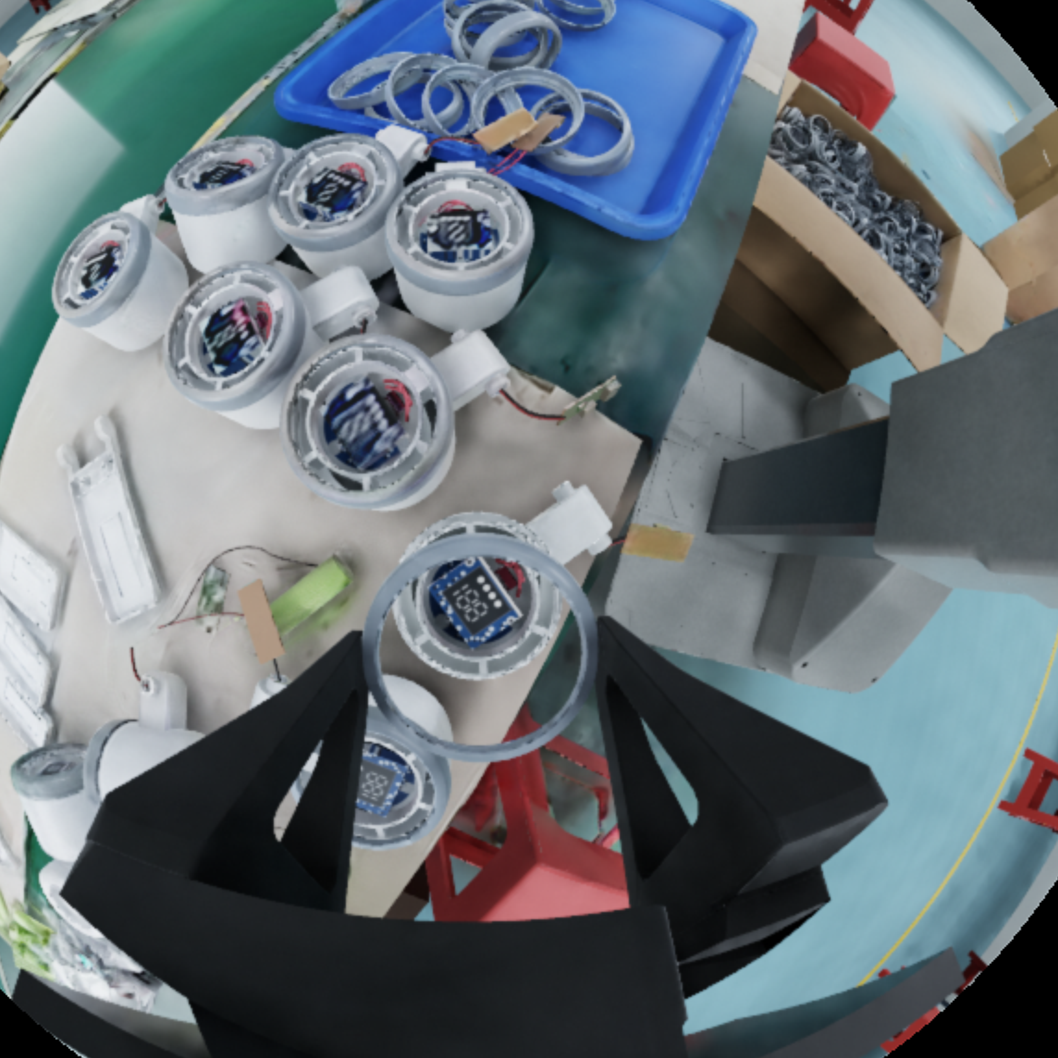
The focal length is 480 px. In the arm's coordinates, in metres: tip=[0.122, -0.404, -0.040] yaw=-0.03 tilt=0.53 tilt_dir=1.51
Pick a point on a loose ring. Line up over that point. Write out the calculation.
Loose ring: at (455, 71)
Going straight down, the gripper lands at: (477, 615)
Error right in the image ~ -0.008 m
Error up in the image ~ 0.276 m
Image right, in the arm's axes = (cos(yaw), sin(yaw)) = (cos(-0.03), sin(-0.03)) = (1.000, -0.030)
Image up, in the arm's axes = (-sin(yaw), cos(yaw)) = (0.030, 1.000)
Move = error right * image right + error up * image up = -0.008 * (1.000, -0.030) + 0.276 * (0.030, 1.000) = (0.000, 0.276) m
Goal = tip + move = (0.122, -0.404) + (0.000, 0.276) = (0.122, -0.128) m
Distance to move = sqrt(0.000**2 + 0.276**2) = 0.276 m
Lined up already (within 0.02 m)? 0.276 >= 0.02, so no
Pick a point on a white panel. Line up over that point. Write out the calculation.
White panel: at (30, 722)
Going straight down, the gripper lands at: (477, 615)
Error right in the image ~ -0.287 m
Error up in the image ~ -0.100 m
Image right, in the arm's axes = (cos(yaw), sin(yaw)) = (cos(-0.03), sin(-0.03)) = (1.000, -0.030)
Image up, in the arm's axes = (-sin(yaw), cos(yaw)) = (0.030, 1.000)
Move = error right * image right + error up * image up = -0.287 * (1.000, -0.030) + (-0.100) * (0.030, 1.000) = (-0.290, -0.091) m
Goal = tip + move = (0.122, -0.404) + (-0.290, -0.091) = (-0.168, -0.495) m
Distance to move = sqrt((-0.290)**2 + (-0.091)**2) = 0.304 m
Lined up already (within 0.02 m)? 0.304 >= 0.02, so no
